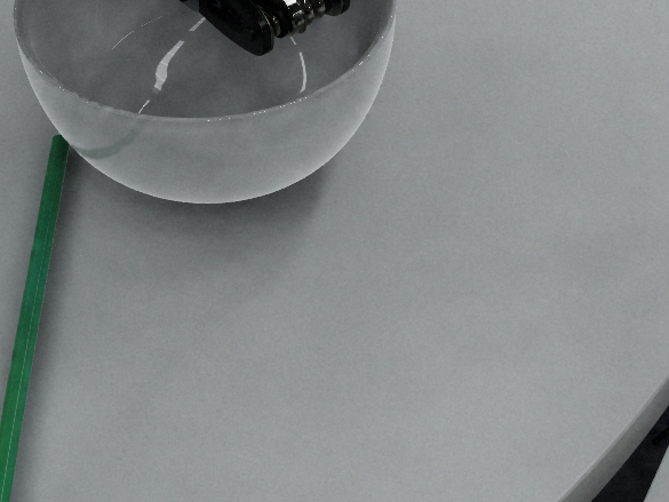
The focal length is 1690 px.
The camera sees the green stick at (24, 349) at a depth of 63.4 cm.
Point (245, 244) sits 68.3 cm from the camera.
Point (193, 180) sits 64.1 cm from the camera.
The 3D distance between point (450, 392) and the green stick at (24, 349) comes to 16.0 cm.
